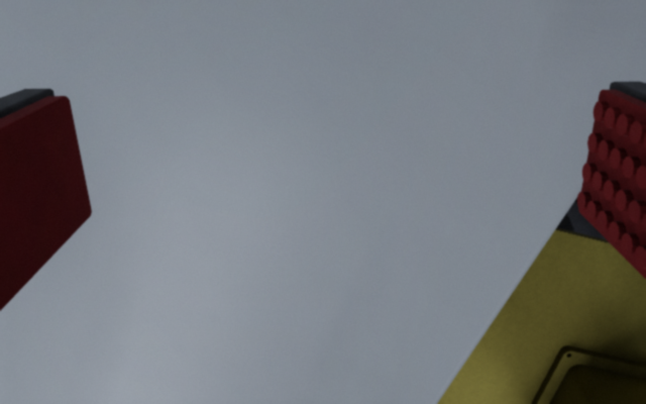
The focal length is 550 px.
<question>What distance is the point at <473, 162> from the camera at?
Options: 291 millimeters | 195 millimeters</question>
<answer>195 millimeters</answer>
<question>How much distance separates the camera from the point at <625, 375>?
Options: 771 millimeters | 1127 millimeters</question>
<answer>771 millimeters</answer>
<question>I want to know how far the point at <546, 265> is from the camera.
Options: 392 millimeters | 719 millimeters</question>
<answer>719 millimeters</answer>
